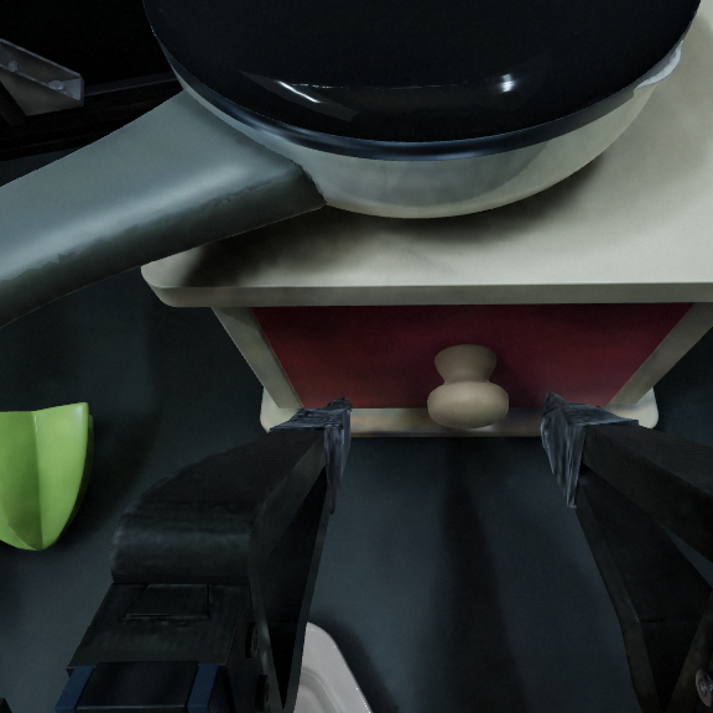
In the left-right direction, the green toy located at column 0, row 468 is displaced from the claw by 0.139 m left.
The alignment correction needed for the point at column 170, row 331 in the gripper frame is 0.110 m left and 0.019 m down.
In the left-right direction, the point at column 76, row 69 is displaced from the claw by 0.176 m left.
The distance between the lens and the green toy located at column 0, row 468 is 0.182 m.
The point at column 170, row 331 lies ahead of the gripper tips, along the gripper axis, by 0.089 m.
